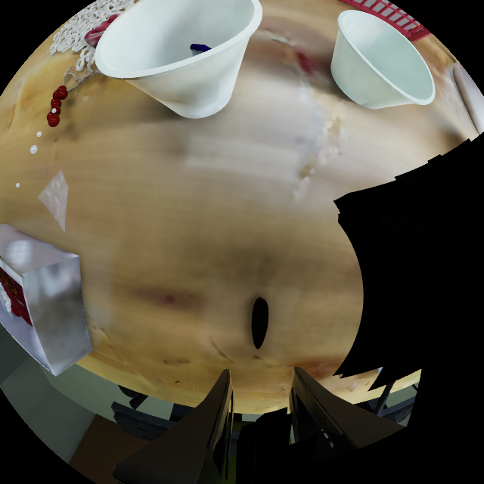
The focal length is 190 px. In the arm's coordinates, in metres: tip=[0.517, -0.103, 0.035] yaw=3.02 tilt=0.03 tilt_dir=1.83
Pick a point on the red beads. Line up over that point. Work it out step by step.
Red beads: at (57, 123)
Going straight down, the gripper lands at: (255, 331)
Error right in the picture ≈ -0.152 m
Error up in the picture ≈ 0.165 m
Picture right, in the arm's axes = (cos(yaw), sin(yaw)) = (cos(3.02), sin(3.02)) = (-0.993, 0.121)
Picture up, in the arm's axes = (-sin(yaw), cos(yaw)) = (-0.121, -0.993)
Move = error right × picture right + error up × picture up = -0.152 × (-0.993, 0.121) + 0.165 × (-0.121, -0.993) = (0.131, -0.182) m
Target = tip + move = (0.517, -0.103) + (0.131, -0.182) = (0.648, -0.285) m
Length of the move = √(0.131² + (-0.182)²) = 0.224 m
Lined up before the move (within 0.02 m)? 0.224 ≥ 0.02, so no
